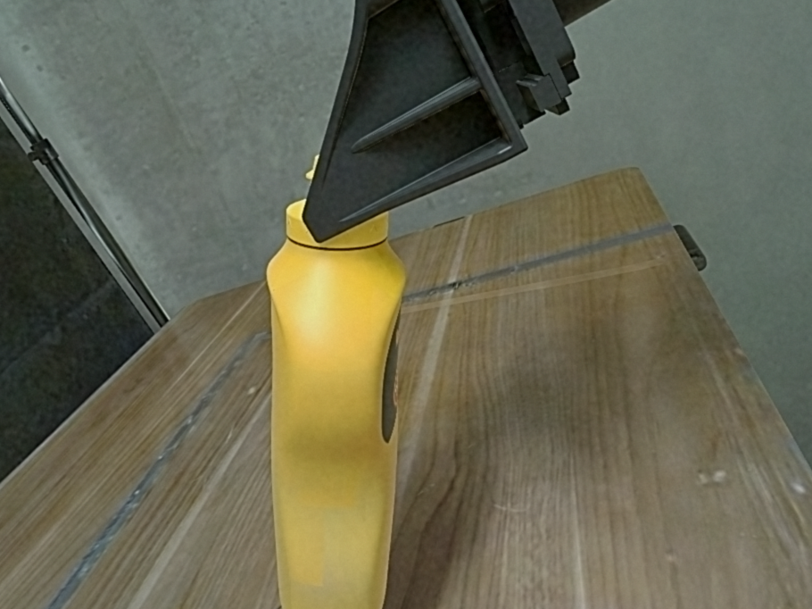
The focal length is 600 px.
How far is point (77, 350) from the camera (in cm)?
87.2
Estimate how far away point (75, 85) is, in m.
0.958
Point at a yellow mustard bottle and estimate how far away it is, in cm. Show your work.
Location: (319, 455)
Edges: (271, 435), (397, 437)
Span in pixels = sqrt((397 - 271)^2 + (437 - 435)^2) = 126 px
Physical span ≈ 5.1 cm
Depth = focal length * physical span / span in pixels = 600 * 5.1 / 126 = 24.3 cm
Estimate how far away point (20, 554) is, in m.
0.520
